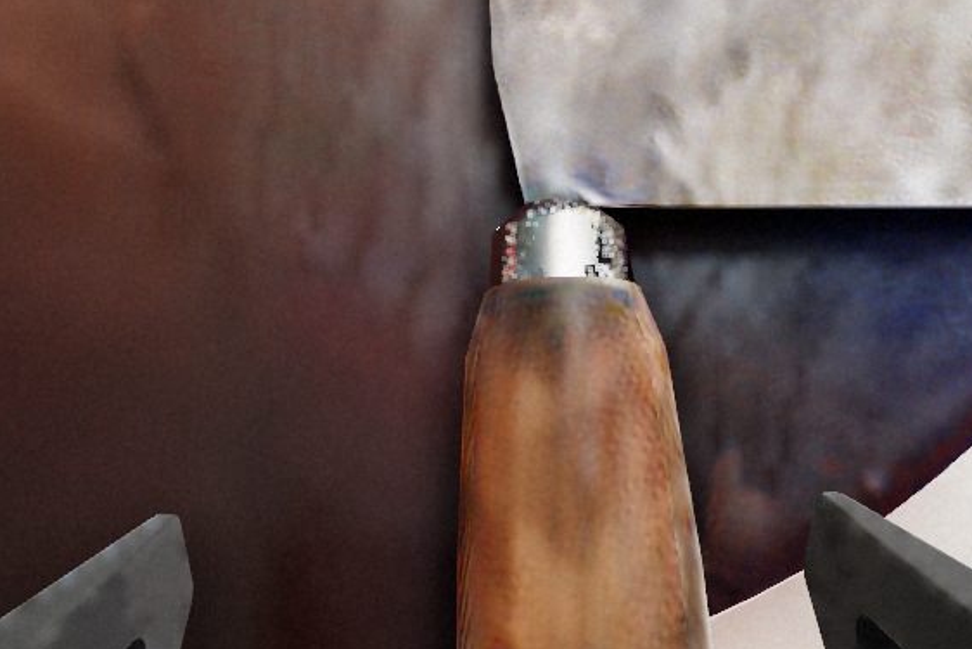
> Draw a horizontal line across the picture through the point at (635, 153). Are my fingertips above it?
Nope.
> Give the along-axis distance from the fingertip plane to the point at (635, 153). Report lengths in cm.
To be level with the point at (635, 153), the gripper must still advance 5.0cm.
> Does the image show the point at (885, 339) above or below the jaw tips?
The point at (885, 339) appears above the jaw tips in the image.
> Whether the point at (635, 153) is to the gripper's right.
Yep
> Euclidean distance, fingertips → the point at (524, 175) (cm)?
Distance from the claw tips to the point at (524, 175) is estimated at 5.9cm.
